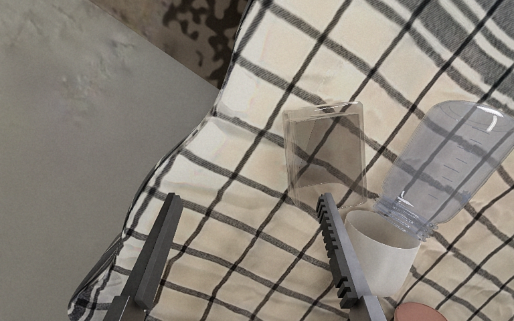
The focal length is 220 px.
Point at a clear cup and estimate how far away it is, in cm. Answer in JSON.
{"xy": [331, 131], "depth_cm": 17.0}
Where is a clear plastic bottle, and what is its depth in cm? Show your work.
Pixel: (462, 134)
Edges: (402, 231), (487, 105)
Span in the image = sqrt((487 - 402)**2 + (231 - 105)**2) = 152 px
True span ~ 12.4 cm
Distance = focal length * true span / span in the image = 220 * 12.4 / 152 = 17.9 cm
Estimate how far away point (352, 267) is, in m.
0.095
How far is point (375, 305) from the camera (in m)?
0.081
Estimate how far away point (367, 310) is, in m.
0.079
